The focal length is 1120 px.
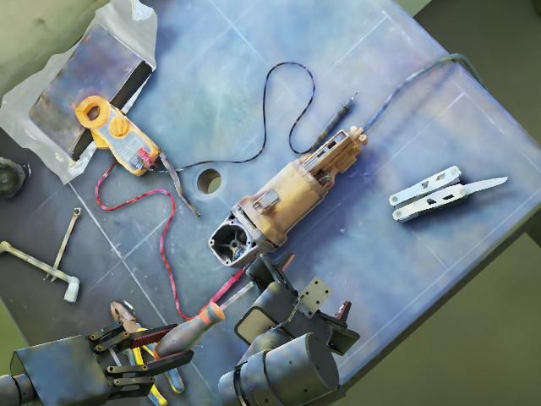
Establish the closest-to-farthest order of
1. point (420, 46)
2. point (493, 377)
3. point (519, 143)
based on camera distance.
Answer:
point (519, 143), point (420, 46), point (493, 377)

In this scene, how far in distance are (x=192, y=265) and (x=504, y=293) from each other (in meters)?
0.803

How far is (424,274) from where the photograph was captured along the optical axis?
1519 millimetres

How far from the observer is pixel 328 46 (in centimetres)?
168.6

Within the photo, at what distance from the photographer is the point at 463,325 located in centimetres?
223.0

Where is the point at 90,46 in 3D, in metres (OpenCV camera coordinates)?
(-0.290, -0.250, 1.796)

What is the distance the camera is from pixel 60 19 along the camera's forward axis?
6.149 feet

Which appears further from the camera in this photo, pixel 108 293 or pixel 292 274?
pixel 108 293

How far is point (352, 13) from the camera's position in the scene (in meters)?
1.686

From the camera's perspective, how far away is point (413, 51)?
162.6cm

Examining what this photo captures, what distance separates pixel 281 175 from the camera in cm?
157.5

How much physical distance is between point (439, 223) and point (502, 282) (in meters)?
0.741

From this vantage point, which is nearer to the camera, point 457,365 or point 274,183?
point 274,183

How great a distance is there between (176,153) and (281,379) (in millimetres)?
753

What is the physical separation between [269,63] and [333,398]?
0.769 metres

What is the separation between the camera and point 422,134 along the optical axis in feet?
5.191

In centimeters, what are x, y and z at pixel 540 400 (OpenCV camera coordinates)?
(51.4, 37.6, 212.8)
